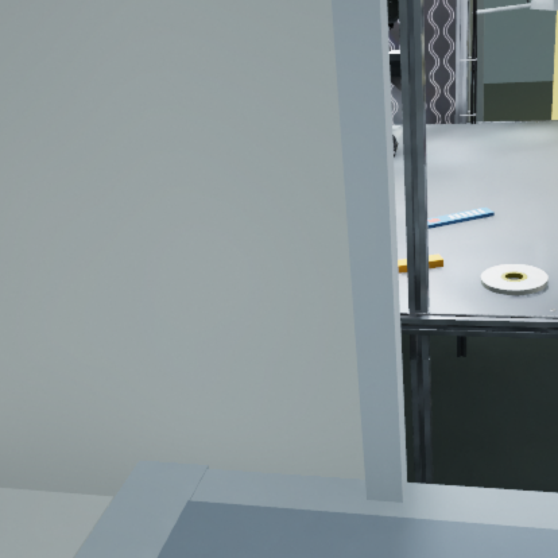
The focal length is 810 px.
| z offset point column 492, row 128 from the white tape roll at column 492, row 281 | 0.90 meters |
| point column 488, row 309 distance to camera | 1.26 meters |
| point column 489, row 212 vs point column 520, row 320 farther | point column 489, row 212 |
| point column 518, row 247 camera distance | 1.47 meters |
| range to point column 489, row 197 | 1.73 meters |
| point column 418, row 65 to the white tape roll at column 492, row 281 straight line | 0.40 meters |
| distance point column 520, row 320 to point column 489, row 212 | 0.45 meters |
